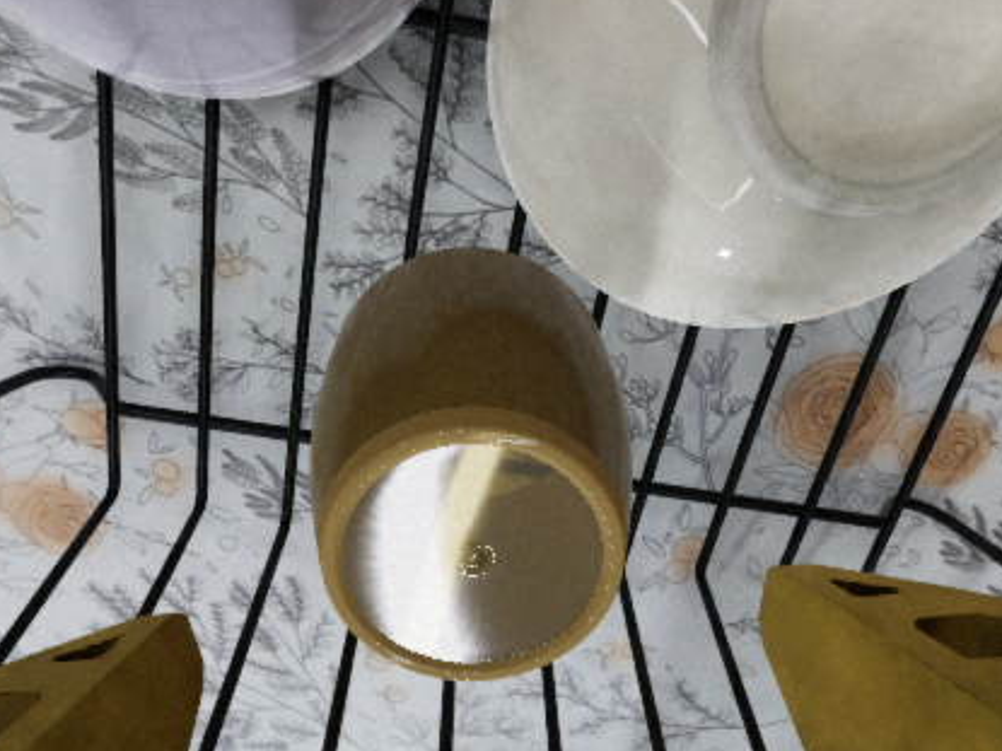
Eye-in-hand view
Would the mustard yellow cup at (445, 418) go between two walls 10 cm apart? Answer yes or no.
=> yes
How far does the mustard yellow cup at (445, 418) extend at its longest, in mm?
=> 91 mm
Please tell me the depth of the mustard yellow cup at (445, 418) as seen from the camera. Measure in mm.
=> 97 mm
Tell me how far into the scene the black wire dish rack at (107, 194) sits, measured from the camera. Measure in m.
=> 0.161 m
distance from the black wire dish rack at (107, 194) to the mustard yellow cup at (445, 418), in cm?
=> 11.7 cm
